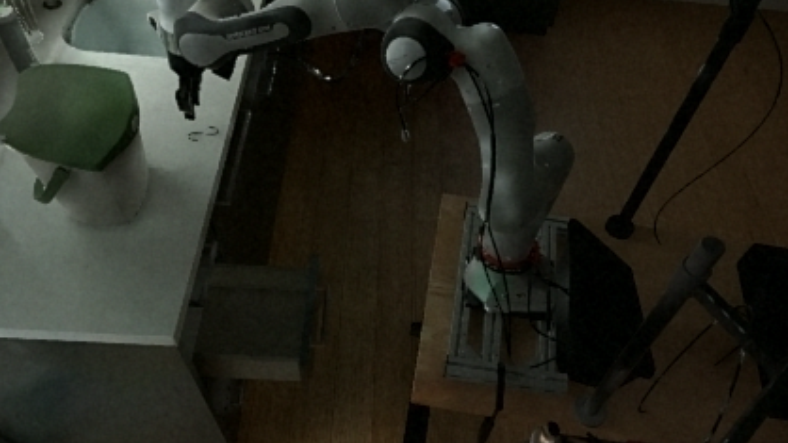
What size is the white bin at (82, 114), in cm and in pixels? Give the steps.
Actual size ≈ 29.8 cm
Edge pixels: (70, 64), (70, 216)
Size in pixels = 216 - 64 = 152 px
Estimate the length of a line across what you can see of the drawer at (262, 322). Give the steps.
Actual size ≈ 28.5 cm
Edge pixels: (254, 378), (272, 266)
Size in pixels = sqrt((272 - 254)^2 + (378 - 266)^2) = 113 px
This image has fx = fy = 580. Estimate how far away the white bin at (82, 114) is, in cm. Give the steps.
Depth = focal length * actual size / size in pixels = 580 * 29.8 / 152 = 113.7 cm
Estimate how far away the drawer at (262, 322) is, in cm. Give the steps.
Depth = focal length * actual size / size in pixels = 580 * 28.5 / 113 = 146.3 cm
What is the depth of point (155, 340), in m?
1.113
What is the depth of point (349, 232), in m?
2.434
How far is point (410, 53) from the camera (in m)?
0.919
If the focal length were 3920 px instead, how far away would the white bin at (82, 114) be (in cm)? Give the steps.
Depth = focal length * actual size / size in pixels = 3920 * 29.8 / 152 = 768.5 cm
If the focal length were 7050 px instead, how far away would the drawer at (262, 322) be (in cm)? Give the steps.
Depth = focal length * actual size / size in pixels = 7050 * 28.5 / 113 = 1778.1 cm
